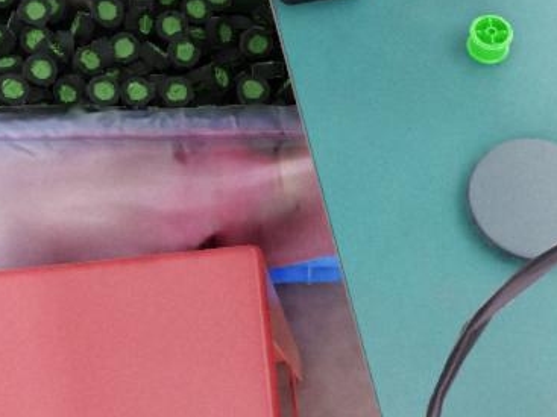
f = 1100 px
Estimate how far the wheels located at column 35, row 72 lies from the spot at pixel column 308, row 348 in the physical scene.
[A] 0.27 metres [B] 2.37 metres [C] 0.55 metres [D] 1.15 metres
[C]
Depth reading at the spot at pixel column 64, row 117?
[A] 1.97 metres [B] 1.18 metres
[B]
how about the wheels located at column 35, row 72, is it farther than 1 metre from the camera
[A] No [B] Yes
[B]
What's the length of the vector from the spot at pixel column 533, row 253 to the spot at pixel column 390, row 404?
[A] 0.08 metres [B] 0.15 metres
[B]
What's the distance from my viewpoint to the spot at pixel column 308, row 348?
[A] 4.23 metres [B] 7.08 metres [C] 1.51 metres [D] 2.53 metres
[C]
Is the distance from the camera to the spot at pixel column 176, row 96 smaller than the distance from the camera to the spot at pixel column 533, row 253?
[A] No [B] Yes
[A]
